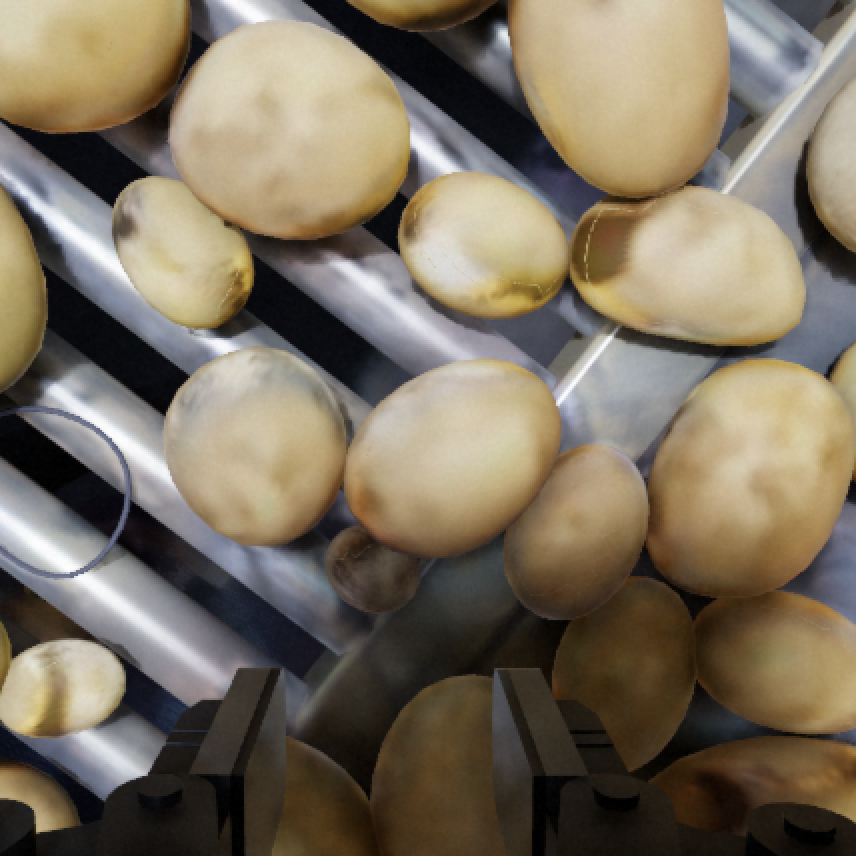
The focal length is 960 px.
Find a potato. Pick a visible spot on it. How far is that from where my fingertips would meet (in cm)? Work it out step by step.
Where the fingertips would meet: at (388, 746), depth: about 14.4 cm
Potato: at (335, 147), depth: about 17.5 cm
Ahead = object depth - fingertip depth = 17.5 - 14.4 = 3.1 cm
Right of the fingertips: about -0.9 cm
Down from the fingertips: about -9.8 cm
Total distance = sqrt(ahead^2 + right^2 + down^2) = sqrt(3.1^2 + (-0.9)^2 + (-9.8)^2) = 10.3 cm
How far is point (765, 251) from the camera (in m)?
0.185
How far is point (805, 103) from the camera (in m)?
0.205
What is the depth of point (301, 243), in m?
0.209
